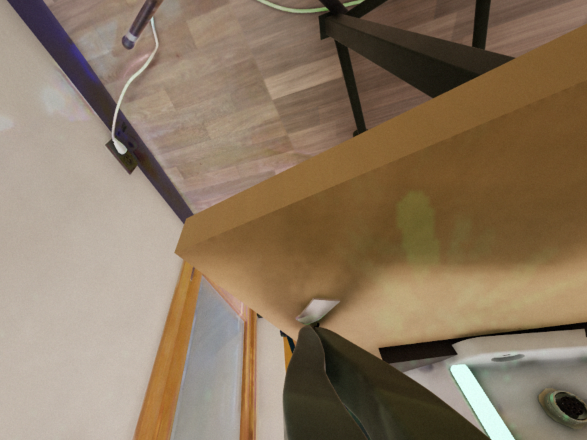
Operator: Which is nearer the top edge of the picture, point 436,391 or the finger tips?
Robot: the finger tips
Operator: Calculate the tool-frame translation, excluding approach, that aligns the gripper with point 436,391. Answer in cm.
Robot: right by 10, then down by 5
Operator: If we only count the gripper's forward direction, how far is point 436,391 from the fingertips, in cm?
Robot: 3
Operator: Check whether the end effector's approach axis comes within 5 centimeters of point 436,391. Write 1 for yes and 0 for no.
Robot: 0
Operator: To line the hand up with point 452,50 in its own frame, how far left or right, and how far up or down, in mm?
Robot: right by 155, then up by 245
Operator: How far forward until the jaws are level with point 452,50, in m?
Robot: 0.06
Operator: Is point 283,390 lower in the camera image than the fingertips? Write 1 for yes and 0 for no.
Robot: 1
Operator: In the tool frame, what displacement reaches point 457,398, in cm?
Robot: right by 10, then down by 4, then forward by 2
